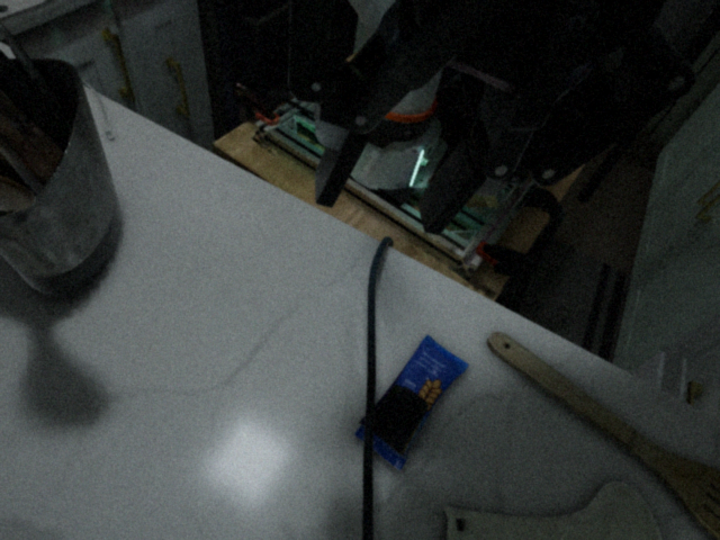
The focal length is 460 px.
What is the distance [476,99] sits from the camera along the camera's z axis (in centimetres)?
82.8

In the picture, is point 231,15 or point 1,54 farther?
point 231,15

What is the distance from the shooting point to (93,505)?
1.167ft

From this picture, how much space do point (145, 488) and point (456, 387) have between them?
0.948 ft

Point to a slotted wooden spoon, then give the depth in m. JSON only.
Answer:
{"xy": [678, 475], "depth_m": 0.432}

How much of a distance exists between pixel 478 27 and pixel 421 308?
39.8 cm

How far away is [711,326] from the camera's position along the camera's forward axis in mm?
1030

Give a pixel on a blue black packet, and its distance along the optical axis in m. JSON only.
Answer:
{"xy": [395, 420], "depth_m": 0.415}

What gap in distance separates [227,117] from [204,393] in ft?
3.584

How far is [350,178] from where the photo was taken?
2.804 feet

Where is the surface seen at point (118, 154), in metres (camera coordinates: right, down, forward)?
(-0.304, -0.145, 0.578)

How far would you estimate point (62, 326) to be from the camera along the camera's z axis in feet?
1.431

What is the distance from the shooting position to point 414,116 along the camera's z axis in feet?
2.347

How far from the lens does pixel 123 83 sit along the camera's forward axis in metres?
1.001

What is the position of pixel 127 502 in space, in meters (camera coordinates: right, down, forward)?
(-0.183, 0.183, 0.360)

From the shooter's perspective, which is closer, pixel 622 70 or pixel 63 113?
pixel 622 70

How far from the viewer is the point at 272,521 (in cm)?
36.7

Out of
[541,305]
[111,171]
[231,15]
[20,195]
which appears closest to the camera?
[20,195]

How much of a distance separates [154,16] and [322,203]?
1.055 meters
